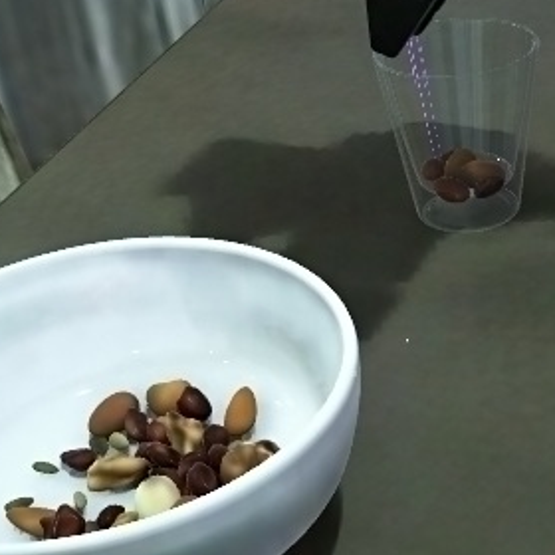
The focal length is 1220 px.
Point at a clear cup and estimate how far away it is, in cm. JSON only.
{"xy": [466, 88], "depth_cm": 52.3}
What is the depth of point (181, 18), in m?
1.09
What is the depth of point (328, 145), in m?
0.68
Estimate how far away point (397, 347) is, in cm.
49.8
